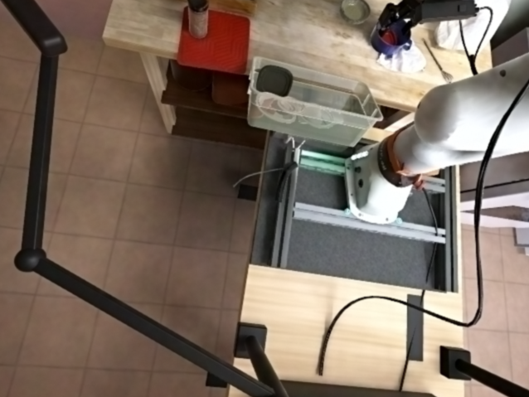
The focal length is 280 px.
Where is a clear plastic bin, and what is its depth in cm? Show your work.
Position in the image: (339, 113)
Edges: (248, 89), (382, 117)
Apparent span = sqrt((382 - 248)**2 + (117 - 89)**2) = 137 px
Real span ~ 34.8 cm
Depth = focal length * real span / apparent span = 280 * 34.8 / 137 = 71.1 cm
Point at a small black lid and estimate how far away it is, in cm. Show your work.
Position in the image: (279, 84)
Edges: (258, 76), (292, 84)
Apparent span = sqrt((292 - 258)**2 + (84 - 76)**2) = 35 px
Real span ~ 10.1 cm
Depth = focal length * real span / apparent span = 280 * 10.1 / 35 = 80.8 cm
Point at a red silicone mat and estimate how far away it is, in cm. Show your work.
Position in the image: (217, 55)
Edges: (180, 35), (248, 45)
Apparent span = sqrt((248 - 180)**2 + (45 - 35)**2) = 69 px
Real span ~ 18.6 cm
Depth = focal length * real span / apparent span = 280 * 18.6 / 69 = 75.5 cm
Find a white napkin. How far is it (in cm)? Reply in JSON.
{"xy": [404, 60], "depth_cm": 85.6}
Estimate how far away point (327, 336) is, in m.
0.696
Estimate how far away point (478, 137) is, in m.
0.411
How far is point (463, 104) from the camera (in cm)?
39.7
